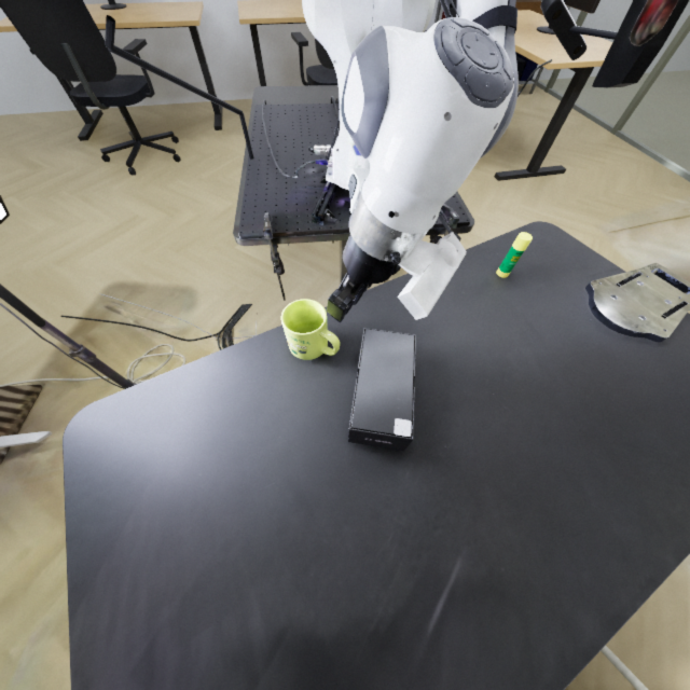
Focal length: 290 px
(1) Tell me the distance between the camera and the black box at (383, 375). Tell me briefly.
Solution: Estimated at 19.9 in.
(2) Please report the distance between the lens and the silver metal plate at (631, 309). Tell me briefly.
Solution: Somewhere near 26.3 in.
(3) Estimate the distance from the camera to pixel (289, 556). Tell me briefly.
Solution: Estimated at 16.8 in.
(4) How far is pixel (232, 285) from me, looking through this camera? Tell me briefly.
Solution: Roughly 67.8 in from the viewpoint.
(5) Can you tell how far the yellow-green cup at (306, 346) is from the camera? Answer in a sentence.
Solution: The camera is 22.1 in from the yellow-green cup at (306, 346).
